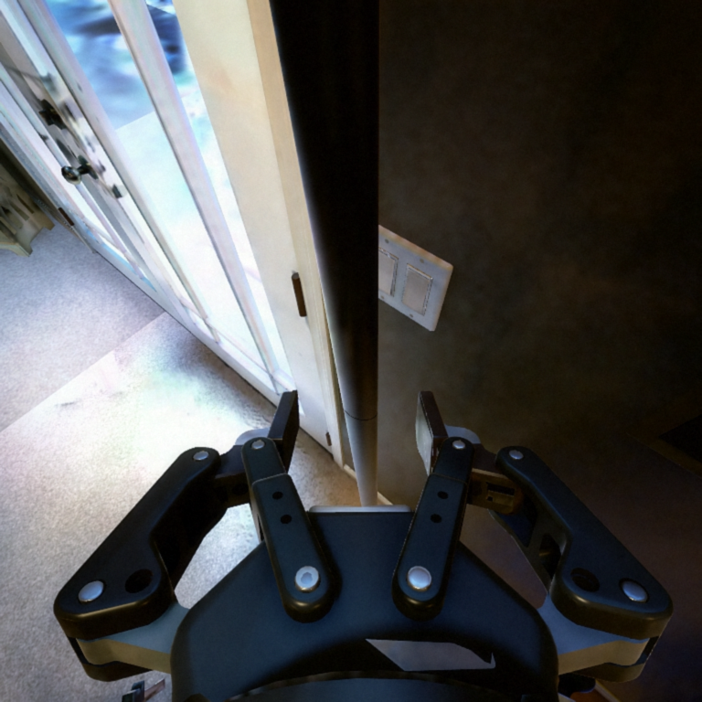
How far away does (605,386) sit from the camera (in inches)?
14.14

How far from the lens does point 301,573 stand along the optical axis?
8.7 cm

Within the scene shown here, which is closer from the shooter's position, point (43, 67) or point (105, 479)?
point (43, 67)

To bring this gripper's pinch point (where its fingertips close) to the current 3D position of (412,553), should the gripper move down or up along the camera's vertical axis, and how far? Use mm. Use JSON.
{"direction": "down", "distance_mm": 23}

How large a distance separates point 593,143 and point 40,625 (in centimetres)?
184.2

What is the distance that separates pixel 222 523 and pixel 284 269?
1.126 meters

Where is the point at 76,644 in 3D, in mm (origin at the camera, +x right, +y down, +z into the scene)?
(-65, 69, 91)

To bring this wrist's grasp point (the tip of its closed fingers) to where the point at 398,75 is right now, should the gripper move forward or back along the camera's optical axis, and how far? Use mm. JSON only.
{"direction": "forward", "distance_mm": 105}

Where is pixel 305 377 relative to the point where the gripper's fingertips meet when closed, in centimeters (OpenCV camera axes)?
(-12.1, 4.3, 82.8)

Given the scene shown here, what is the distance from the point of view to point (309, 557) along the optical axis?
0.091 meters

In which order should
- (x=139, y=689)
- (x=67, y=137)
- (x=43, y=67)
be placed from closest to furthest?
1. (x=139, y=689)
2. (x=43, y=67)
3. (x=67, y=137)

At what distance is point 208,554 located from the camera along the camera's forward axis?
134.8cm

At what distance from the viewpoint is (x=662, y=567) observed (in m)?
0.498

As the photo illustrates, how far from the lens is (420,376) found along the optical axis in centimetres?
58.7

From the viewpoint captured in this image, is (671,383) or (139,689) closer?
(671,383)

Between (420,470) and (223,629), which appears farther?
(420,470)

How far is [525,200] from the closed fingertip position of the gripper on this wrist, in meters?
0.216

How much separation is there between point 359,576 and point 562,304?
0.312 metres

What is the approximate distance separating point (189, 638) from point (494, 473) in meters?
0.098

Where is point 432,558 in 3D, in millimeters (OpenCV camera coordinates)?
(19, 49, 91)

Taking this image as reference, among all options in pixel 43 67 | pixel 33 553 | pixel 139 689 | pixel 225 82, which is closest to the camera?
pixel 225 82

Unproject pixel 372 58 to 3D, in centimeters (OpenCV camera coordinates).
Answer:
(0.4, -5.7, 7.5)

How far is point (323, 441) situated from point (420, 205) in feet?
3.895

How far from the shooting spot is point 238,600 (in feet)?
0.288

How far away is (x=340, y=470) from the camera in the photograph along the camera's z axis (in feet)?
4.901

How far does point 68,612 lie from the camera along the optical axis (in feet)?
0.274

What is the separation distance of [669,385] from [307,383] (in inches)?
32.41
